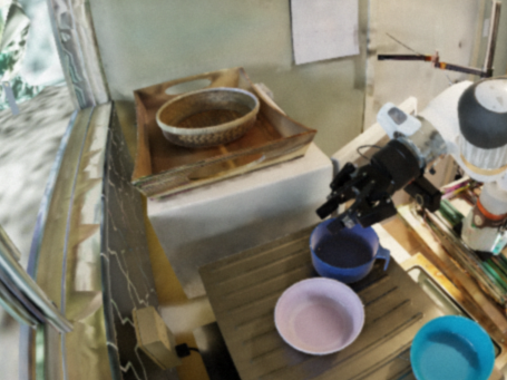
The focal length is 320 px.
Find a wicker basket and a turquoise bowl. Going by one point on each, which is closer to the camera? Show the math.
Wicker basket: pixel (197, 125), depth ≈ 77.2 cm
Turquoise bowl: pixel (448, 349), depth ≈ 33.0 cm
Comparison: 33.0 < 77.2
Closer: turquoise bowl
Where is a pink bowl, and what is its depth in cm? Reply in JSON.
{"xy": [315, 301], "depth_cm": 42.0}
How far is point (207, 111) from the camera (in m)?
0.836
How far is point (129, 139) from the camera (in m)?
1.044
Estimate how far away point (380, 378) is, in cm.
31.6
